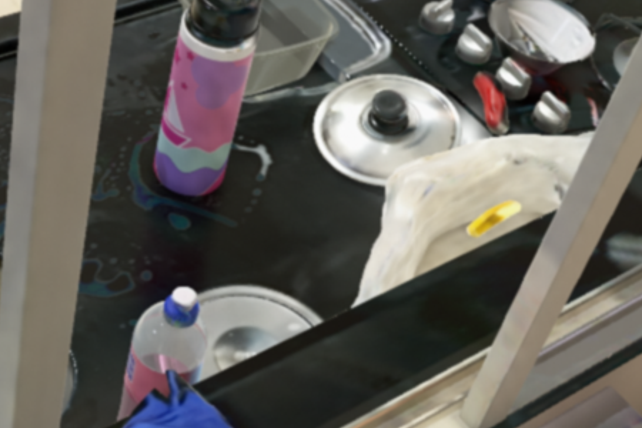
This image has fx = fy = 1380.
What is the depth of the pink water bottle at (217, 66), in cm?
128.9
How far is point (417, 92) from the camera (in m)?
1.483
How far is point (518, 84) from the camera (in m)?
1.519
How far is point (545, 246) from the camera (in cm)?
78.5
